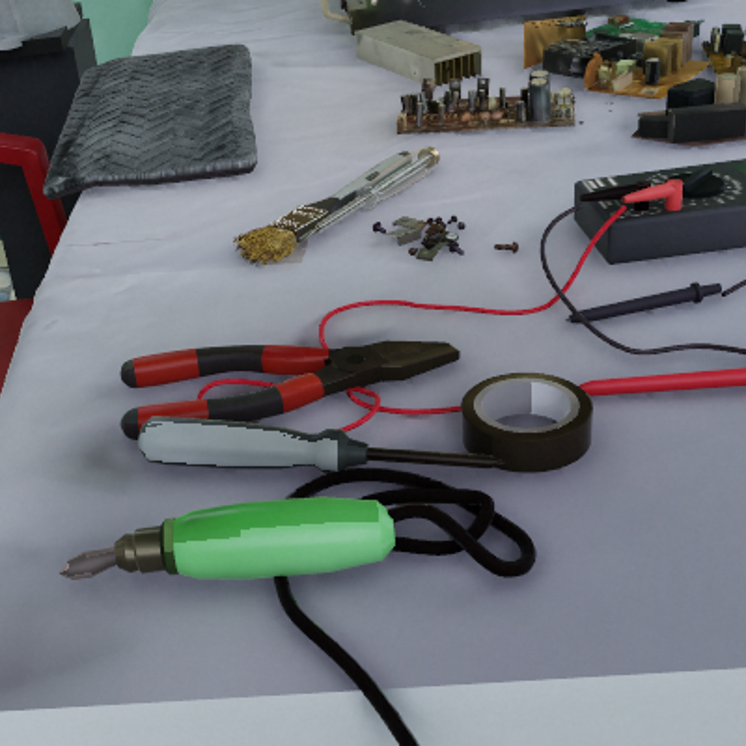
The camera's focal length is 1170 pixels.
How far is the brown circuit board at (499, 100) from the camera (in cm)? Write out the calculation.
Real span: about 14.0 cm
Opposite edges: (402, 106), (576, 97)
Span in the image = sqrt((576 - 402)^2 + (106 - 97)^2) = 174 px
Depth = focal length * real span / span in the image = 1170 * 14.0 / 174 = 94.1 cm
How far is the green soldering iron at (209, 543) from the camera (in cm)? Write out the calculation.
Real span: about 13.6 cm
Opposite edges: (82, 553), (393, 529)
Span in the image = sqrt((393 - 82)^2 + (553 - 529)^2) = 312 px
Depth = focal length * real span / span in the image = 1170 * 13.6 / 312 = 51.0 cm
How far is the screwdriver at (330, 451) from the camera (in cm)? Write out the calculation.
Real span: about 17.9 cm
Opposite edges: (138, 439), (505, 462)
Span in the image = sqrt((505 - 138)^2 + (462 - 439)^2) = 368 px
Depth = focal length * real span / span in the image = 1170 * 17.9 / 368 = 56.9 cm
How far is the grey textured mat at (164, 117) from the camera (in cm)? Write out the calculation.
Real span: about 17.2 cm
Opposite edges: (61, 131), (249, 107)
Span in the image = sqrt((249 - 61)^2 + (131 - 107)^2) = 190 px
Depth = focal length * real span / span in the image = 1170 * 17.2 / 190 = 105.9 cm
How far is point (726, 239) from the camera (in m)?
0.71
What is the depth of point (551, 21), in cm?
106.9
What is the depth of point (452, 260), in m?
0.76
